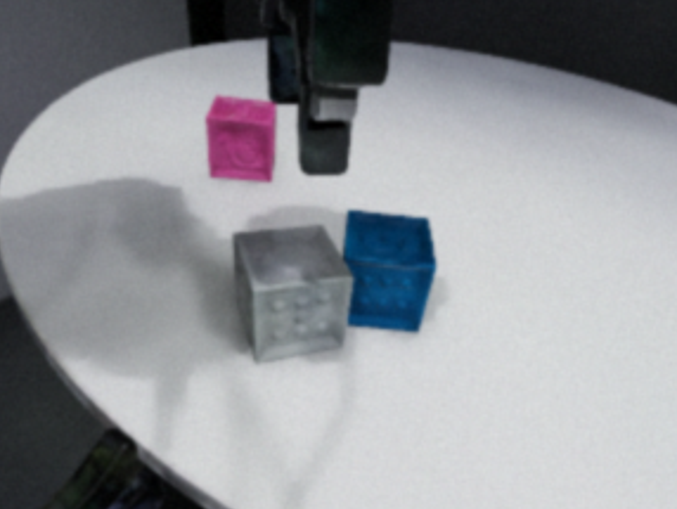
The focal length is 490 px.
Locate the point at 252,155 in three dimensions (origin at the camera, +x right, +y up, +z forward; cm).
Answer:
(-7.4, 8.2, 44.1)

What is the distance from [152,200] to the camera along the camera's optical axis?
1.344 feet

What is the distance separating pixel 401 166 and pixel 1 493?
0.970 meters

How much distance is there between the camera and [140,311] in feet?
0.990

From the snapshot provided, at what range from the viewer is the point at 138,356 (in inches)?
10.70

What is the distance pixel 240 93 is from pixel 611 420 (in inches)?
21.68

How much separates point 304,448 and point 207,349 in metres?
0.086

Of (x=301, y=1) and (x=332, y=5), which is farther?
(x=301, y=1)

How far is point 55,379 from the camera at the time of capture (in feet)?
3.730

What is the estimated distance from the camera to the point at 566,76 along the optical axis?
91.8cm

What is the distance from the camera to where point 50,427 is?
1034 millimetres

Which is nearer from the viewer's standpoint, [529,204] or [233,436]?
[233,436]

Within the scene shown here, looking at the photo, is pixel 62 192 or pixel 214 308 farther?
pixel 62 192

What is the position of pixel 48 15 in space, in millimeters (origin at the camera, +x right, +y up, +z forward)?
(-637, 516, 1193)

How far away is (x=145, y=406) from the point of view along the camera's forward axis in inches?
9.64

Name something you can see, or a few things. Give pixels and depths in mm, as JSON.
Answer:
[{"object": "pink block", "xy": [230, 133], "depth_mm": 434}, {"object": "blue block", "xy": [396, 275], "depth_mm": 287}, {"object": "grey block", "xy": [316, 280], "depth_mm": 253}]

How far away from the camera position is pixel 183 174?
0.451 metres

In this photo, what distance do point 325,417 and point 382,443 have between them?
33mm
